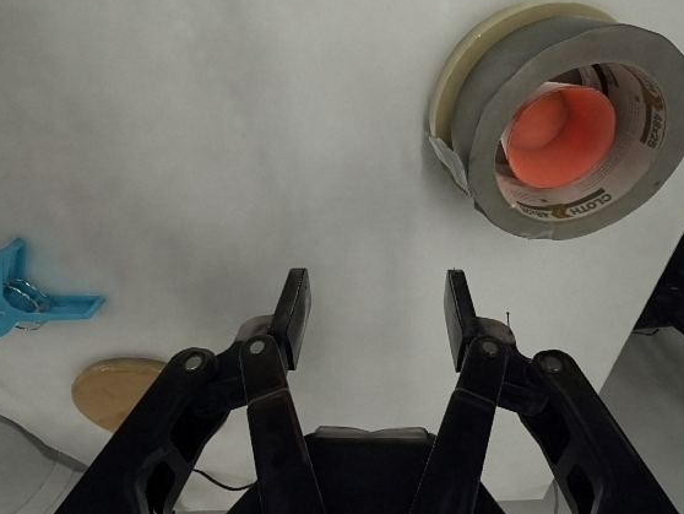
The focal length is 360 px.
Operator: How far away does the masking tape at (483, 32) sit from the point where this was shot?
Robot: 0.166 metres
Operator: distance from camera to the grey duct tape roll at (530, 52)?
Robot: 0.133 metres
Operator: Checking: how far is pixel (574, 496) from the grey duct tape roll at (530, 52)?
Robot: 0.155 metres
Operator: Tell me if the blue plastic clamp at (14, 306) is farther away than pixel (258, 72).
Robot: yes
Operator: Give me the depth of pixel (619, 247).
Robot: 0.265 metres
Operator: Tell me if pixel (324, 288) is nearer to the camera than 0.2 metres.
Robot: no
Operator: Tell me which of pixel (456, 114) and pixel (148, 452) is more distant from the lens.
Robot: pixel (456, 114)
